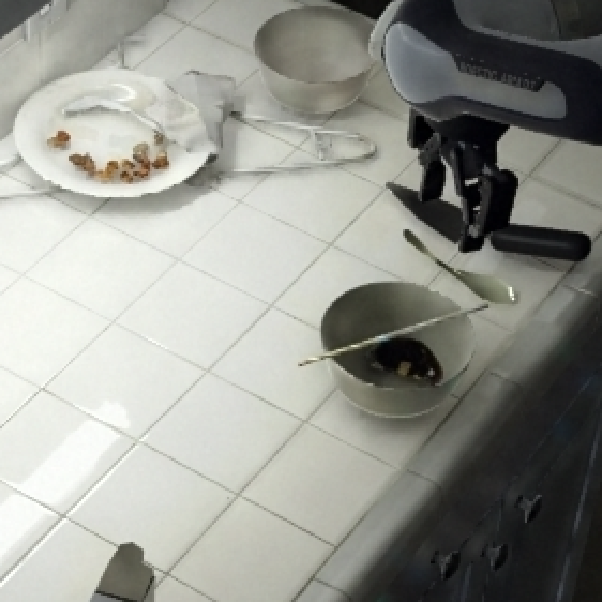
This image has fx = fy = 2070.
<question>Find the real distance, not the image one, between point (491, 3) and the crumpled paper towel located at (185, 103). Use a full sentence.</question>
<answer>Going straight from point (491, 3) to the crumpled paper towel located at (185, 103) covers 0.65 metres.</answer>
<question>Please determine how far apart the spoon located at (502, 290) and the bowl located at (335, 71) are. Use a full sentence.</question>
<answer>Measured in 3D, the distance from the spoon located at (502, 290) to the bowl located at (335, 71) is 0.38 metres.</answer>
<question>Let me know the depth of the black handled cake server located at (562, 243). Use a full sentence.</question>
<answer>In camera coordinates, the black handled cake server located at (562, 243) has a depth of 2.06 metres.</answer>
